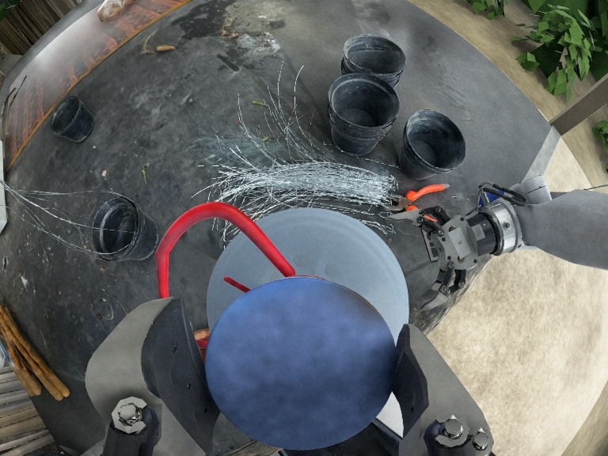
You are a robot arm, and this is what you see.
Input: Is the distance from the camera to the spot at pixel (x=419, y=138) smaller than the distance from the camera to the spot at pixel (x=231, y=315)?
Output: No
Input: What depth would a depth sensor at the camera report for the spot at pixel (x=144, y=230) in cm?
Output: 49.3
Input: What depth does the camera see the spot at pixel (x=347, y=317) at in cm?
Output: 7.8
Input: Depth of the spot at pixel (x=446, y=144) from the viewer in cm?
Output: 53.5
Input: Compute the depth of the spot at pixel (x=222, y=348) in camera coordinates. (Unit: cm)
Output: 7.5
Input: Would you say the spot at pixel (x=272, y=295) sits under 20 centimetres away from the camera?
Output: Yes
